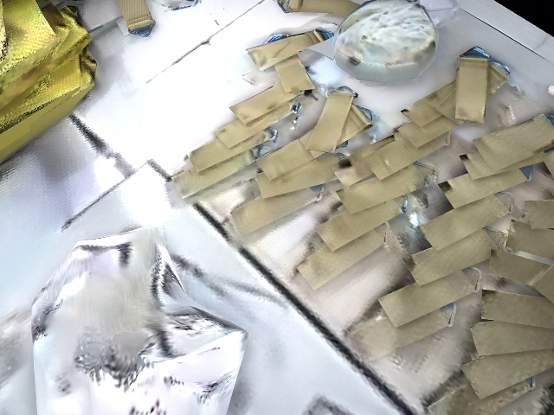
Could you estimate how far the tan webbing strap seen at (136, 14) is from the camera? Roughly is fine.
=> Roughly 102 cm
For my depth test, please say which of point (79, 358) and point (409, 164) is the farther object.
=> Point (409, 164)
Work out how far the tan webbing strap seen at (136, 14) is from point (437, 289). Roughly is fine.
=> Roughly 62 cm
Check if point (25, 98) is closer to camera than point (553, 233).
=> No
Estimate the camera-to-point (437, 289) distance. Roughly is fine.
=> Roughly 76 cm
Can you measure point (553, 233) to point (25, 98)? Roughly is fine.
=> Roughly 72 cm
